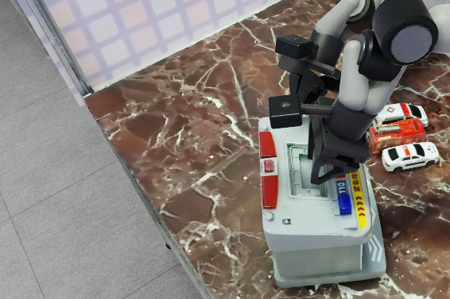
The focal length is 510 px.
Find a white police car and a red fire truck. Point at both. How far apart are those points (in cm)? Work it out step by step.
White police car: at (393, 160), depth ≈ 92.6 cm
Red fire truck: at (396, 129), depth ≈ 94.0 cm
Gap across the image ≈ 6.0 cm
Depth gap = 94.0 - 92.6 = 1.4 cm
Straight-line distance = √(gap across the image² + depth gap²) = √(6.0² + 1.4²) = 6.2 cm
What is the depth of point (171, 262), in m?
1.775
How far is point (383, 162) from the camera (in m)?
0.944
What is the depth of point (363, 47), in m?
0.612
